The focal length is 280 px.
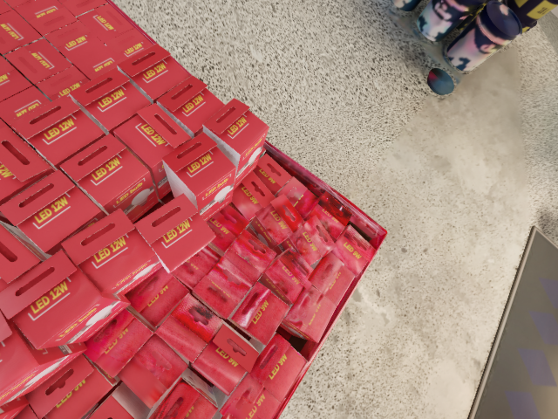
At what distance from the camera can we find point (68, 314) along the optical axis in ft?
0.782

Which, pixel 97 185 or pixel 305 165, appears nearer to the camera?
pixel 97 185

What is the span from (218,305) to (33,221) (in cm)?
21.5

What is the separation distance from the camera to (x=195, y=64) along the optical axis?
1.592 meters

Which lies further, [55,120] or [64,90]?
[64,90]

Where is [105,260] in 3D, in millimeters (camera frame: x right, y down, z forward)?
(-161, 47, 263)

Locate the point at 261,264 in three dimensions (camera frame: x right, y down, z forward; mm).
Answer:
(-25, 75, 393)

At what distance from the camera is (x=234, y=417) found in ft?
1.079

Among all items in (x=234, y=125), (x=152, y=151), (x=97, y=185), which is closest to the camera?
(x=97, y=185)

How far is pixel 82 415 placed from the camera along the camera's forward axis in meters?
0.299

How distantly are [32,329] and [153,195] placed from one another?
0.589 ft

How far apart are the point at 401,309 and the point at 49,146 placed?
1.629 meters

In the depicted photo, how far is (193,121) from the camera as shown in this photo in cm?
33.0

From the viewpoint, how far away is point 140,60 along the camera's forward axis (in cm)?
33.4

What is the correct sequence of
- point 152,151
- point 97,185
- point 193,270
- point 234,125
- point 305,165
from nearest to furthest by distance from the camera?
point 97,185 → point 152,151 → point 234,125 → point 193,270 → point 305,165

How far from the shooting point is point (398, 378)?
1.402m

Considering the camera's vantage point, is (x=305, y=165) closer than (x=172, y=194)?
No

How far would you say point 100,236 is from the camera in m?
0.265

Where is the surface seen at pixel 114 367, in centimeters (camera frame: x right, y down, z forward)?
(-18.5, 17.7, 31.8)

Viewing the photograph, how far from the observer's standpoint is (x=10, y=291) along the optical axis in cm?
23.3

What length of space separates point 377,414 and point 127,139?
1576mm

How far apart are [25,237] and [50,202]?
5.2 centimetres

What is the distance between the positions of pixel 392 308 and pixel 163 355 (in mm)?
1417
